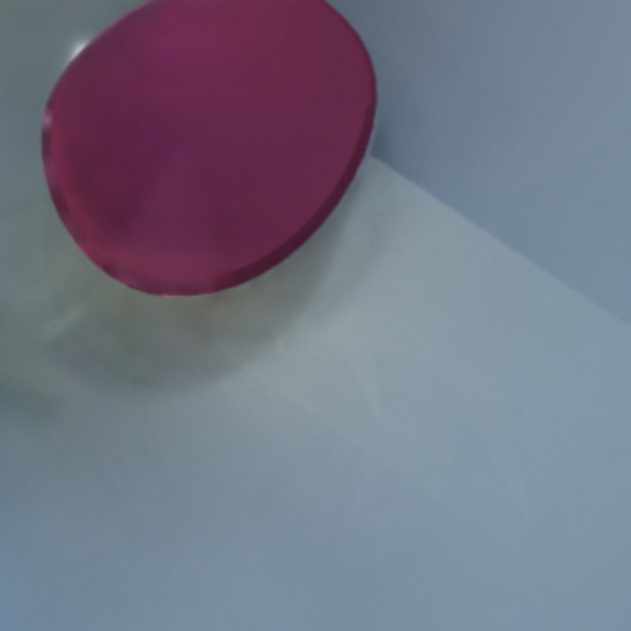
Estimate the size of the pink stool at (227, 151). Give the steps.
Real size ≈ 19.5 cm
Endpoints: (117, 19), (304, 243)
Size in the image = sqrt((304 - 117)^2 + (243 - 19)^2) = 292 px
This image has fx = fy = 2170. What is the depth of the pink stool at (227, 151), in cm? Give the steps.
Depth = focal length * real size / size in the image = 2170 * 19.5 / 292 = 144.9 cm
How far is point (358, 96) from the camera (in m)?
1.41
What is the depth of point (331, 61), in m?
1.42
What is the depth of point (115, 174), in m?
1.37
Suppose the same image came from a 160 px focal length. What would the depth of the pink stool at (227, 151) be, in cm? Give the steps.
Depth = focal length * real size / size in the image = 160 * 19.5 / 292 = 10.7 cm
